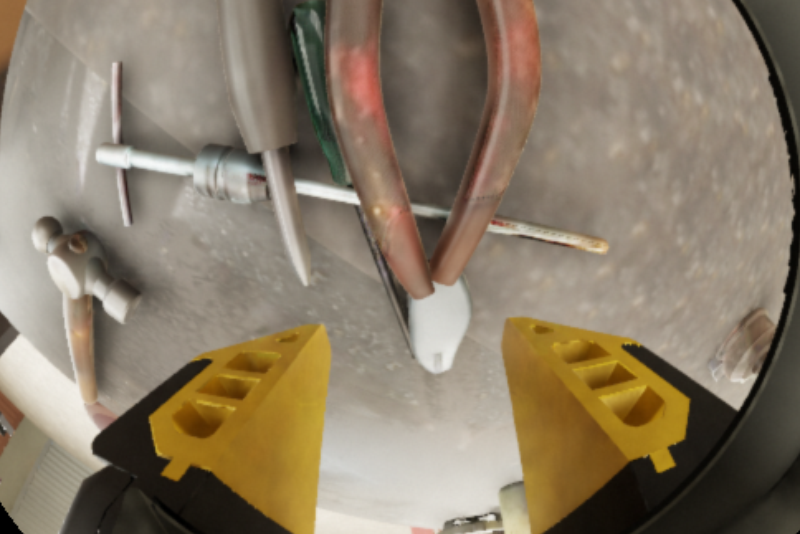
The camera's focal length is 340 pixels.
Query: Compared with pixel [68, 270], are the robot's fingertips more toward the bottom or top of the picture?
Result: bottom
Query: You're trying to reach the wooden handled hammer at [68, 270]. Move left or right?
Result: left
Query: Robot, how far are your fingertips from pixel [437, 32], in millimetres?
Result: ~104 millimetres
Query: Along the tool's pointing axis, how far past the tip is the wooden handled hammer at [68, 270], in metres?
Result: ~0.022 metres
